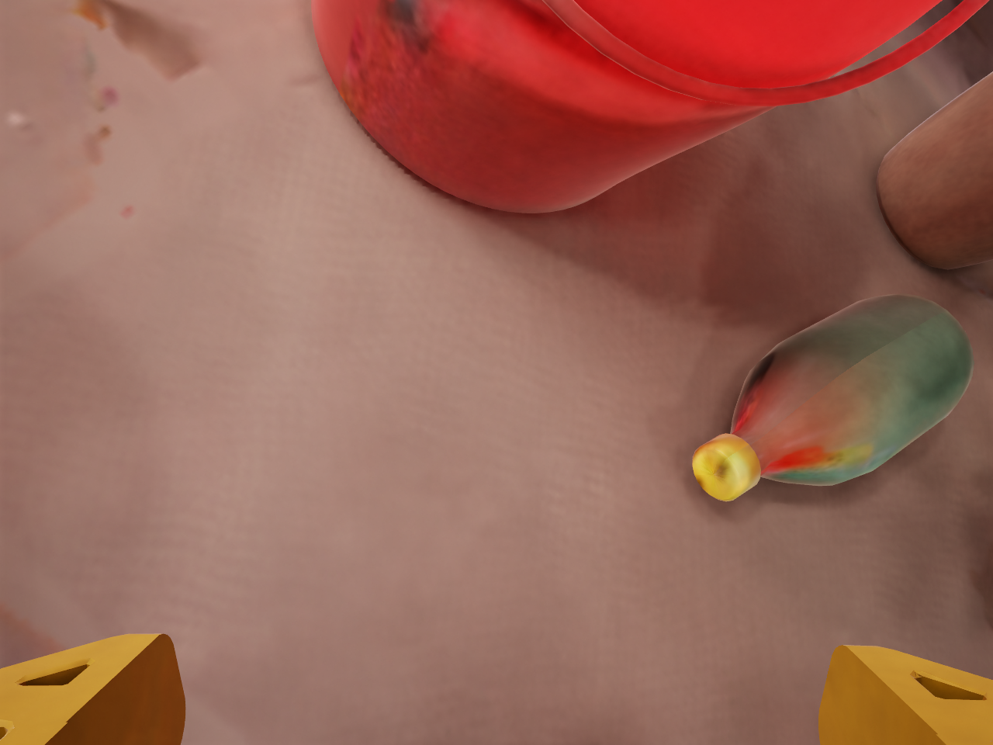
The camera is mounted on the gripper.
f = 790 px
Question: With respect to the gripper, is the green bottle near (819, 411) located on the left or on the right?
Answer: I'd say right.

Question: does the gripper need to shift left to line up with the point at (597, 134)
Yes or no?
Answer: no

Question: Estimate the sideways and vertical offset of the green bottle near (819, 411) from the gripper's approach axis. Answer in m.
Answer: Move 0.159m to the right and 0.123m down.

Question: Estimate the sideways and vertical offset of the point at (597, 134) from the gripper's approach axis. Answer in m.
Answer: Move the gripper 0.038m to the right and 0.015m up.

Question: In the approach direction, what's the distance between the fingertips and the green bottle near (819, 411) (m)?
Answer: 0.288m along the approach axis.

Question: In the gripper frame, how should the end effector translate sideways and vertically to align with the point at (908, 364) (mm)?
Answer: Aligning the claw with the point at (908, 364) in gripper coordinates takes 215mm to the right and 110mm down.

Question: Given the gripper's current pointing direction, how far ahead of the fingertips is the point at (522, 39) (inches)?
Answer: Roughly 9.8in.

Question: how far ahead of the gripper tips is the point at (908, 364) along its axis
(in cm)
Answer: Still 31.8cm.

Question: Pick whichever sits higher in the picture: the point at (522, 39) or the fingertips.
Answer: The point at (522, 39) is higher in the picture.

